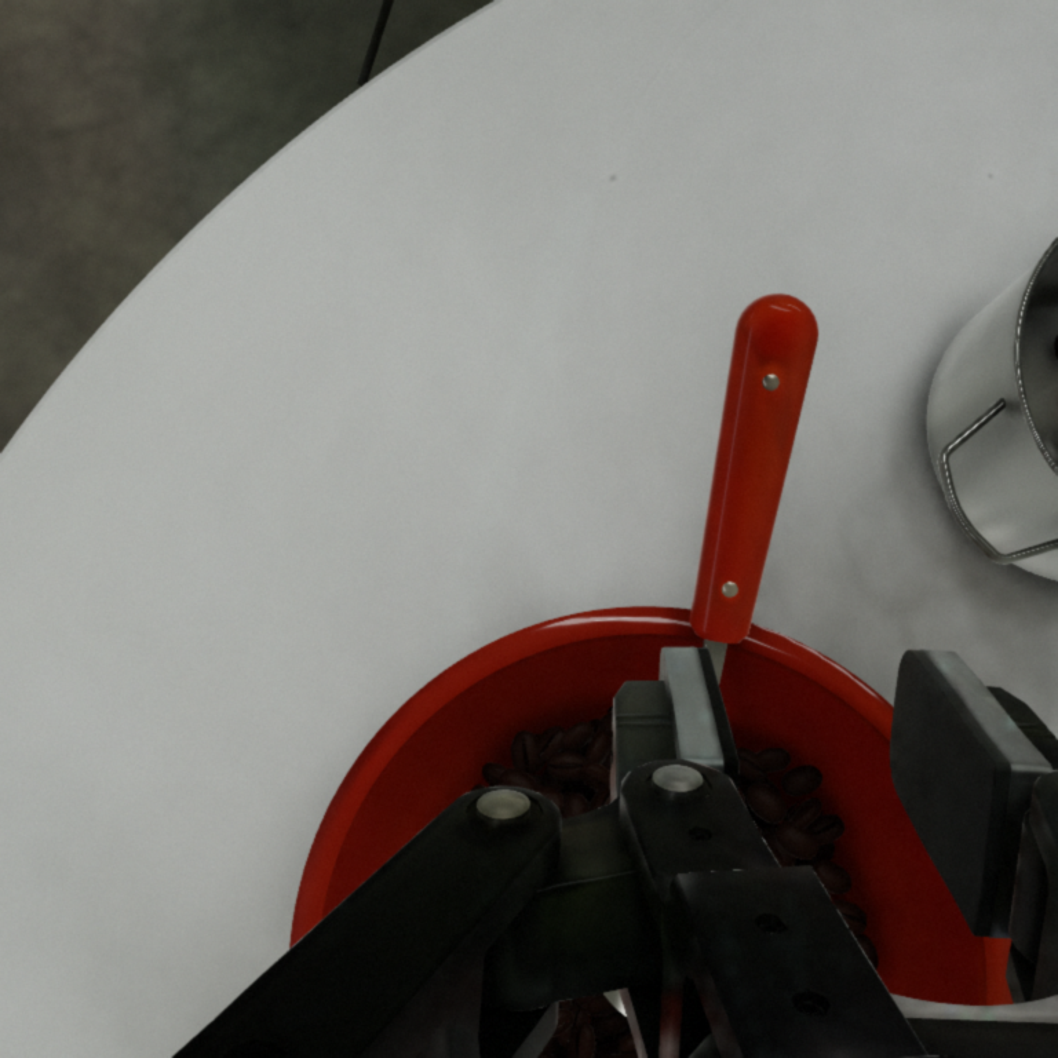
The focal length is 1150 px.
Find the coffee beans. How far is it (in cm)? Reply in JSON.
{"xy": [821, 824], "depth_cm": 29.0}
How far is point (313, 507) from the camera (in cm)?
33.0
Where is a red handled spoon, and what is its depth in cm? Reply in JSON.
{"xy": [765, 404], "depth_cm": 24.8}
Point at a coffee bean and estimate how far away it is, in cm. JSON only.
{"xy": [798, 839], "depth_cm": 28.8}
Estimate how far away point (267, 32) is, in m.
1.157
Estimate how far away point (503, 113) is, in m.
0.348
